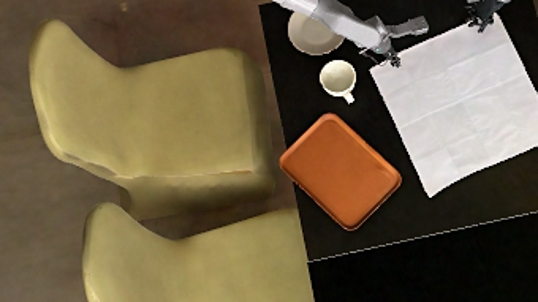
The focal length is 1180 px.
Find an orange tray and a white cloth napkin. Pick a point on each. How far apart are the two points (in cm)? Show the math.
Orange tray: at (320, 163), depth ≈ 334.9 cm
White cloth napkin: at (477, 103), depth ≈ 337.4 cm
Difference across the image ≈ 47.9 cm
Depth difference = 337.4 − 334.9 = 2.5 cm
Straight-line distance = √(difference across the image² + depth difference²) = √(47.9² + 2.5²) = 48.0 cm
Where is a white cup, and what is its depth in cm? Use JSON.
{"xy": [339, 81], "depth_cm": 343.0}
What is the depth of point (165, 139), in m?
3.734
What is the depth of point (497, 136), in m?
3.334
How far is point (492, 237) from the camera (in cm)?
323.5
